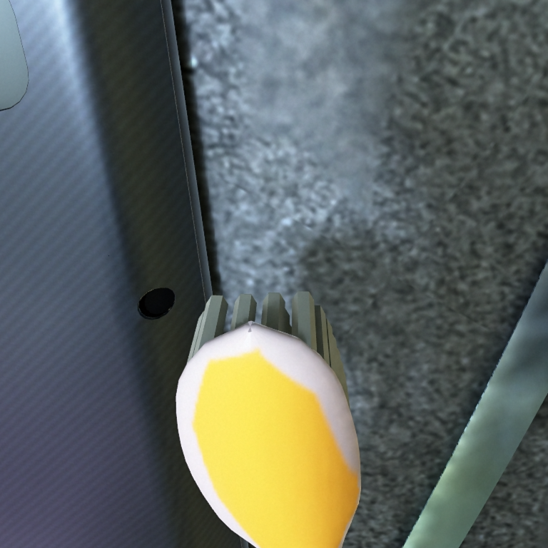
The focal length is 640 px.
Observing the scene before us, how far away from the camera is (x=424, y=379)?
0.444ft

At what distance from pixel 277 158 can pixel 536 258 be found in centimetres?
5.3

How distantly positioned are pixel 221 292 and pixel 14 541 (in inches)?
2.58

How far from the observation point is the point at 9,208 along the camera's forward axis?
9.8cm

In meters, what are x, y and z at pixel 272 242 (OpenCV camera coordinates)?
(0.000, -0.006, 0.122)

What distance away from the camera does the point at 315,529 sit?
66 millimetres

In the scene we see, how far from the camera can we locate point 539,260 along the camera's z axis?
0.123 m

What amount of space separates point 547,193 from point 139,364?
7.9 cm

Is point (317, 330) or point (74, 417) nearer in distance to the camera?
point (317, 330)

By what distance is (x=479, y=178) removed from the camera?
116 mm

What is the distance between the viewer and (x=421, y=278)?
4.92 inches

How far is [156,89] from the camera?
0.317 ft

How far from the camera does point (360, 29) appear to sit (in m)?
0.105

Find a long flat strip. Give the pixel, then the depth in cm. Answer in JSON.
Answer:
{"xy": [527, 347], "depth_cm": 12.9}

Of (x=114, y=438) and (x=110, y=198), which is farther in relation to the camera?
(x=114, y=438)

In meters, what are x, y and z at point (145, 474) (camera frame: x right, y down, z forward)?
(-0.024, 0.038, 0.121)

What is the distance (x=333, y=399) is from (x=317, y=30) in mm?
69

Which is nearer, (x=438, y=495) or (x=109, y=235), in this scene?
(x=109, y=235)
